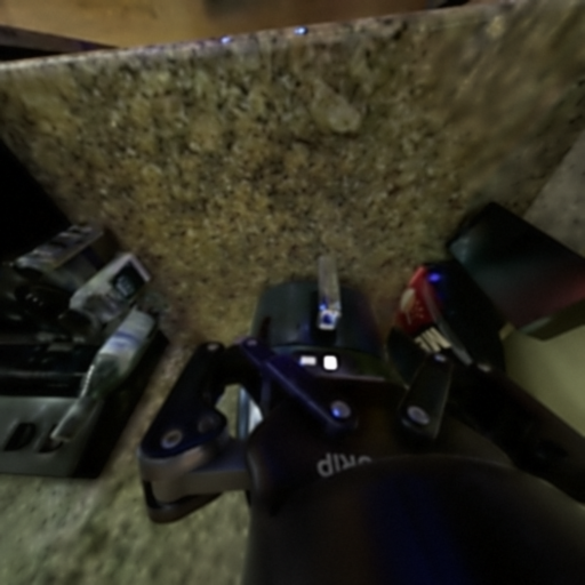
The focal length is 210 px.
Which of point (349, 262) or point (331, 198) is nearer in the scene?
point (331, 198)

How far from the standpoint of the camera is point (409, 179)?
1.048ft

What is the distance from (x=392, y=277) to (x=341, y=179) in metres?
0.230

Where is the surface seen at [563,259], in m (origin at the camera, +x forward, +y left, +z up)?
(0.224, -0.284, 0.034)

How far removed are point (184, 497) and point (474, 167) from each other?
44.6 cm

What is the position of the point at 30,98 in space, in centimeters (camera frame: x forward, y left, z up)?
(27.8, 34.1, 25.2)

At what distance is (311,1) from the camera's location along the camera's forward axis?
75.9cm

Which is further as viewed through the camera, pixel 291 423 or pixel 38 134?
pixel 38 134

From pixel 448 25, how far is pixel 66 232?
1.901 ft

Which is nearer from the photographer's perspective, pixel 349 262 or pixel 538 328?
pixel 538 328

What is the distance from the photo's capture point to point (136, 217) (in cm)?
38.6

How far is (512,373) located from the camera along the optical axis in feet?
1.281

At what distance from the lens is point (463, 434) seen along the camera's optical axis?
2.81 inches

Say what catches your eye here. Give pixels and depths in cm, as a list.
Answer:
- clear bottle (112, 365): 39.1 cm
- small container (121, 275): 41.5 cm
- dark carton (545, 290): 22.9 cm
- small jar (69, 239): 35.1 cm

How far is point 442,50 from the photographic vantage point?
23.1 centimetres

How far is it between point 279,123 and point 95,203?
1.134 ft

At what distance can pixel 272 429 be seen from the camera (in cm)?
6.7

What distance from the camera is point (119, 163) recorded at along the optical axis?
0.326 meters
